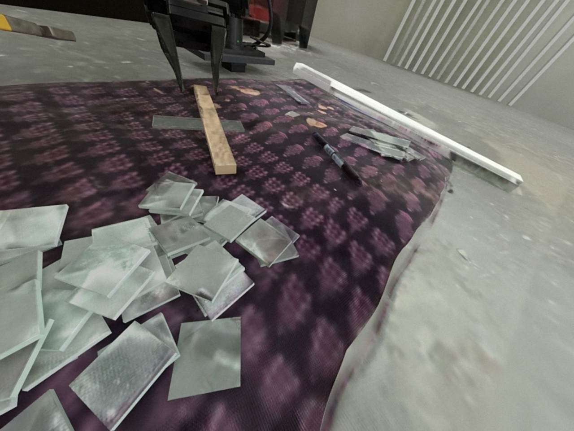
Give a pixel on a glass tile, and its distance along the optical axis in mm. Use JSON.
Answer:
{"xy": [106, 389], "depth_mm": 72}

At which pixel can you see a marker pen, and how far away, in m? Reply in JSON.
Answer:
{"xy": [329, 149], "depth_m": 0.253}

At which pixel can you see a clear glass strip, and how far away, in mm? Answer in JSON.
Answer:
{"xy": [399, 144], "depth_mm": 318}

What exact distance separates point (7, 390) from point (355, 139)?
383 mm

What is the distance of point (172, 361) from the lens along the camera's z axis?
8.3 centimetres

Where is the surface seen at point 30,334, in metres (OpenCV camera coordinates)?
(-0.092, 0.043, 0.069)

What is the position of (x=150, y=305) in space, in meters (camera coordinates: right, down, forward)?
(-0.068, 0.045, 0.095)

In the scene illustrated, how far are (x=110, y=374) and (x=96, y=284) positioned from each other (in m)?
0.04

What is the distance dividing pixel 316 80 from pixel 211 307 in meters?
0.61

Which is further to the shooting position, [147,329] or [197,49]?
[197,49]

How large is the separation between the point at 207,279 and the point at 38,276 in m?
0.09

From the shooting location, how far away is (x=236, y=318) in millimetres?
101

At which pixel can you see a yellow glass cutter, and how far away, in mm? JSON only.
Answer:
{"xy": [57, 34], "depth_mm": 148}

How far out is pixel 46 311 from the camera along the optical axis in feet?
0.28

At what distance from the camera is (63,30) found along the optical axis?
0.15 metres

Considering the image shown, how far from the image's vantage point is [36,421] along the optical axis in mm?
67

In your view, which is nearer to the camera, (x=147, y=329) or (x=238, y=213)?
(x=147, y=329)

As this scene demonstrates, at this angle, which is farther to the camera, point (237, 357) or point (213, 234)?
point (213, 234)

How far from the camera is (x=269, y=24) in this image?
521mm

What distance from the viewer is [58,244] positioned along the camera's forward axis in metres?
0.12

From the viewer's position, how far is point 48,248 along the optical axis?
115 mm
